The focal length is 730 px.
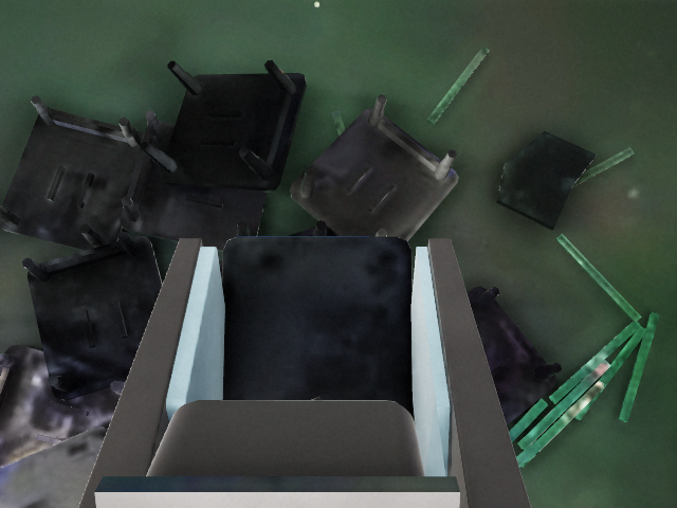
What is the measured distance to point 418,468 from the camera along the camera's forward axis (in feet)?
0.202

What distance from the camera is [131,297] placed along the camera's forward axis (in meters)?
0.229

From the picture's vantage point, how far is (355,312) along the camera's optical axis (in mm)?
150

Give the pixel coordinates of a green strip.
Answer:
[605, 286]

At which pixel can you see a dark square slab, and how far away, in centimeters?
[412, 181], 24.4 centimeters

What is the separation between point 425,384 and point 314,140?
0.468ft

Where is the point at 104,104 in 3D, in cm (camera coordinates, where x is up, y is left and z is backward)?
(5.2, 8.1, -25.2)

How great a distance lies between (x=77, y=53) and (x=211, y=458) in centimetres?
22.9

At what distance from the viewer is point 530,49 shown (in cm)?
26.5

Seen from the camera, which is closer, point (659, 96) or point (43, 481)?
point (43, 481)

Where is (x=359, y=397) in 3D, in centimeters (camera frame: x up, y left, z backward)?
(-2.9, -0.4, -14.7)

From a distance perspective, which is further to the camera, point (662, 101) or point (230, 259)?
point (662, 101)

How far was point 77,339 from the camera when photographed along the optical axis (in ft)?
0.738

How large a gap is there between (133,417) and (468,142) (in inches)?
6.92

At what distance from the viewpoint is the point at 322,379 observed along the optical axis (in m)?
0.148

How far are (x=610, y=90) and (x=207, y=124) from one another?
143mm

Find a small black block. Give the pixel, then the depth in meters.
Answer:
(543, 176), 0.242 meters

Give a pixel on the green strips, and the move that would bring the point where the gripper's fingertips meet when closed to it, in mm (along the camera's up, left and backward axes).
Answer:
(596, 368), offset (-27, -86, -81)

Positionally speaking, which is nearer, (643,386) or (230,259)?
(230,259)

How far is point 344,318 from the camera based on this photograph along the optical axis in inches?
5.90

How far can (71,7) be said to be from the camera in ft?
0.858
